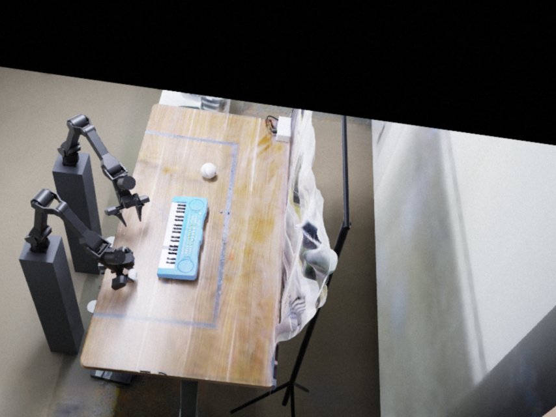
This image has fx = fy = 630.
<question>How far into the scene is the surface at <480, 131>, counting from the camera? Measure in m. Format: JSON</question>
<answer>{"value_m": 1.11}</answer>
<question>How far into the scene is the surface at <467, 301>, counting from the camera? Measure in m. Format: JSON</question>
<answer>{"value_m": 2.40}</answer>
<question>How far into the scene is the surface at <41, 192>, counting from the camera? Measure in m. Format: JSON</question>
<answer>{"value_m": 2.34}</answer>
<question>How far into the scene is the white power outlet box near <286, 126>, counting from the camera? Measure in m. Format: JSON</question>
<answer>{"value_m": 3.24}</answer>
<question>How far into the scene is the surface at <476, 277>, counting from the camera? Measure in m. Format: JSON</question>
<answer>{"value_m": 2.36}</answer>
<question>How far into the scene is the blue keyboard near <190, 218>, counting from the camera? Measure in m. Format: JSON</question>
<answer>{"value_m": 2.79}</answer>
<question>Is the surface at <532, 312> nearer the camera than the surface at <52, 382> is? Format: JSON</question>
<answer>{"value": true}</answer>
